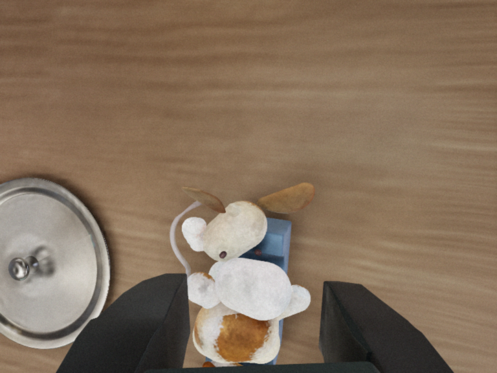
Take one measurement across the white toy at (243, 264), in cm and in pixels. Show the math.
True span ≈ 6.1 cm
Opposite edges: (241, 200), (247, 362)
Span in the image = √((247 − 241)² + (362 − 200)²) = 162 px
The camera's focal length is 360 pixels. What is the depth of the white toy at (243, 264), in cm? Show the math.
Distance = focal length × true span / span in the image = 360 × 6.1 / 162 = 13.6 cm
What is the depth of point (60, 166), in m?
0.202
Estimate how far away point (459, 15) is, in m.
0.153
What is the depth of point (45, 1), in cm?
19.8
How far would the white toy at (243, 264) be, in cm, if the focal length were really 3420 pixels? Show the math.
Distance = focal length × true span / span in the image = 3420 × 6.1 / 162 = 128.8 cm
